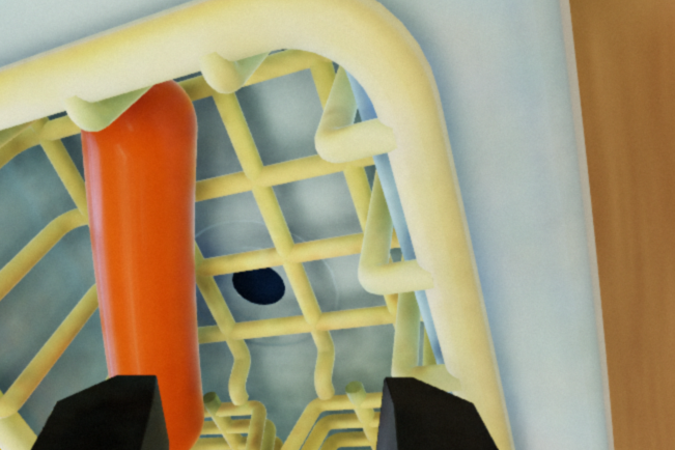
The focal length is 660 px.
(1) Tell me the along-axis distance from the gripper's tips to pixel (43, 260). Give it in centimeters.
Solution: 8.8 centimeters
